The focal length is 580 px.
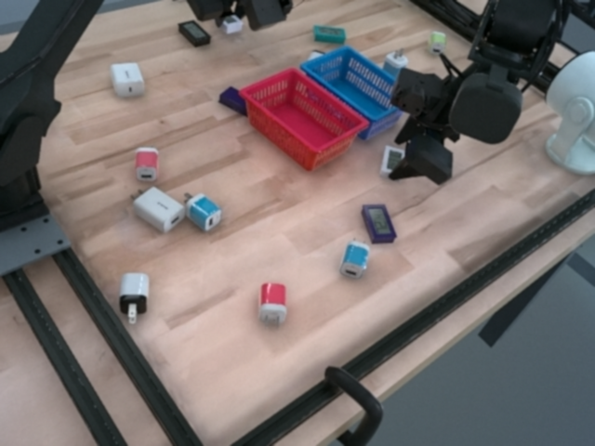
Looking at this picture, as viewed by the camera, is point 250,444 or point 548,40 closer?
point 250,444

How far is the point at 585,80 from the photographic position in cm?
84.5

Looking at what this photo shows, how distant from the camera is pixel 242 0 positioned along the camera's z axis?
894 mm

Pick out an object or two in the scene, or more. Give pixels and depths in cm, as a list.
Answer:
- red plastic basket (318, 140): 85.9 cm
- white charger cube (163, 211): 69.4 cm
- purple digital timer (382, 228): 74.7 cm
- teal green box (333, 32): 104.7 cm
- black box (199, 40): 95.9 cm

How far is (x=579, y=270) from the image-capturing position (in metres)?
1.815

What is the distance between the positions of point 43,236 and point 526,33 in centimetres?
57.9

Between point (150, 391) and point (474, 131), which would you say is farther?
point (474, 131)

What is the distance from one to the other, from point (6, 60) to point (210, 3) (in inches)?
15.42

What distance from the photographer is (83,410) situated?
20.74 inches

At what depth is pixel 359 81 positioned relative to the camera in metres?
0.946

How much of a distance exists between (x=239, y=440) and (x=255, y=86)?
49.6 cm

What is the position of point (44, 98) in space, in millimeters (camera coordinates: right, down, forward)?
(-253, -124, 578)

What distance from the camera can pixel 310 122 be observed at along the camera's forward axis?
2.899ft

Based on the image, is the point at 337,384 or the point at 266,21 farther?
the point at 266,21

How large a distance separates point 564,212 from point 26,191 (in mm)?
700

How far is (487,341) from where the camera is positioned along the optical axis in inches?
61.74

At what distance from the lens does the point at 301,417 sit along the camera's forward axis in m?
0.556

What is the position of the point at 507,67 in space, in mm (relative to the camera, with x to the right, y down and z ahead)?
(237, -176, 652)
